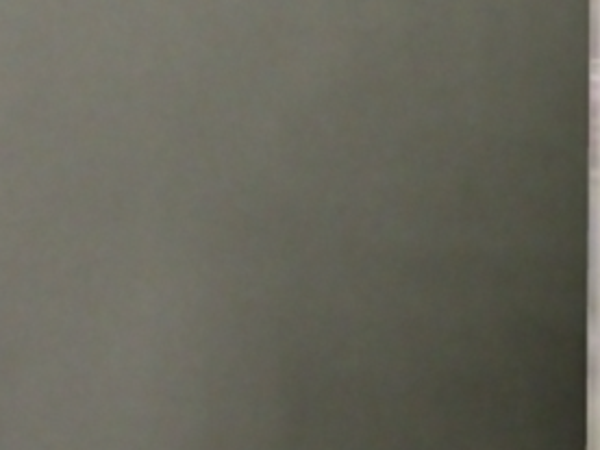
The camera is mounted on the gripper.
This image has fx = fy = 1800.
[request] At what distance from the camera does the surface at (325, 209) appear, in mm? Answer in a sentence.
[reply] From the lens, the surface at (325, 209) is about 220 millimetres away.
[request] At what distance from the camera does the surface at (216, 92) appear, in mm? Answer in a sentence.
[reply] From the lens, the surface at (216, 92) is about 218 millimetres away.
[request] At what distance from the camera does the surface at (405, 72) appear, in mm? Answer in a sentence.
[reply] From the lens, the surface at (405, 72) is about 214 millimetres away.
[request] At what distance from the camera does the surface at (311, 101) appear, in mm? Answer in a sentence.
[reply] From the lens, the surface at (311, 101) is about 217 millimetres away.
[request] At what distance from the camera does the surface at (98, 209) appear, in mm? Answer in a sentence.
[reply] From the lens, the surface at (98, 209) is about 224 millimetres away.
[request] At what distance from the camera does the surface at (198, 342) appear, in mm? Answer in a sentence.
[reply] From the lens, the surface at (198, 342) is about 226 millimetres away.
[request] Please report the distance between the lens and the surface at (481, 177). Report lengths in mm. Answer in a sentence.
[reply] Measured from the camera, the surface at (481, 177) is 216 millimetres away.
